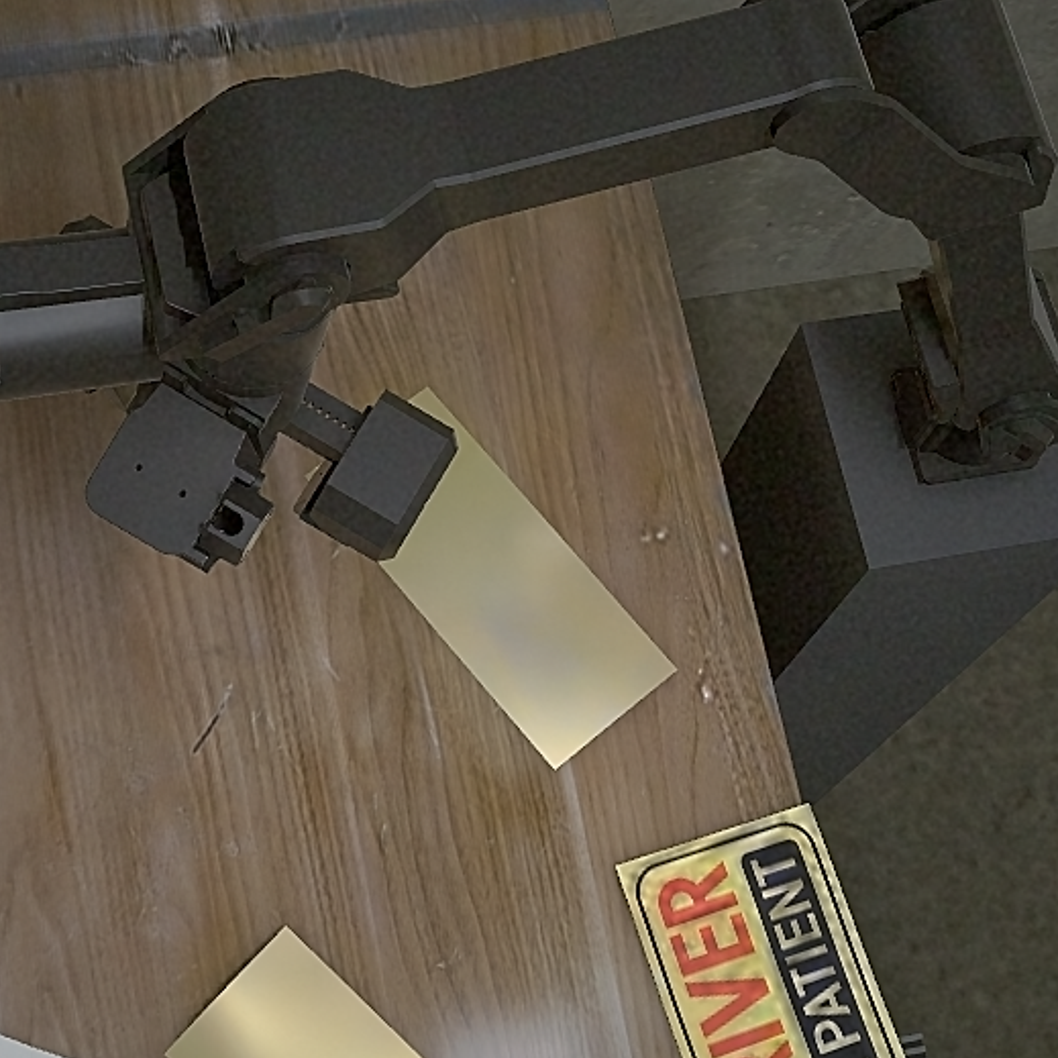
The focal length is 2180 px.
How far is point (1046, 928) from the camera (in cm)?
194.5
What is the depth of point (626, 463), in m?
1.12
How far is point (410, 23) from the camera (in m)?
1.20
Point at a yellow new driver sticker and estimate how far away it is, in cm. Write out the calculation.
Location: (751, 912)
Edges: (664, 1005), (857, 937)
Apparent size = √((857 - 664)² + (1005 - 937)²) = 205 px
Physical size ≈ 10.0 cm
Distance = focal length × physical size / apparent size = 2180 × 10.0 / 205 = 106.3 cm
